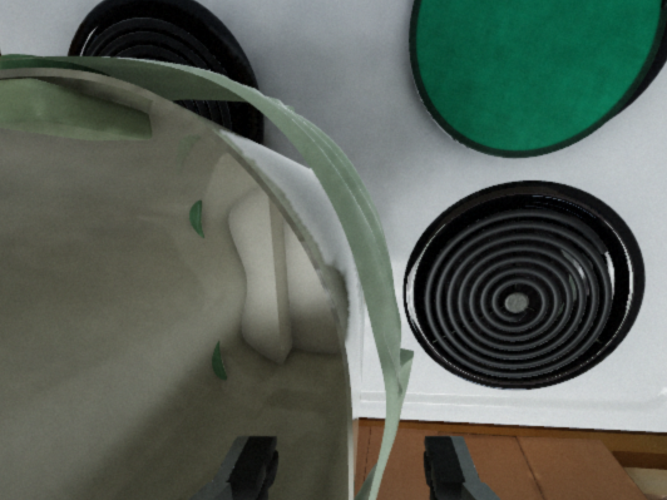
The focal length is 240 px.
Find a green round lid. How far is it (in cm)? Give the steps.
Location: (484, 21)
Endpoints: (409, 48), (657, 48)
Apparent size = 657 - 409 = 248 px
True size ≈ 19.1 cm
Depth = focal length × true size / apparent size = 240 × 19.1 / 248 = 18.5 cm
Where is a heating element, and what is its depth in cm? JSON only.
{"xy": [512, 305], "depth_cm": 26.3}
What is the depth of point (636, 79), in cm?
19.4
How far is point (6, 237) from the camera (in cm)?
12.1
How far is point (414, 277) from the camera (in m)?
0.278
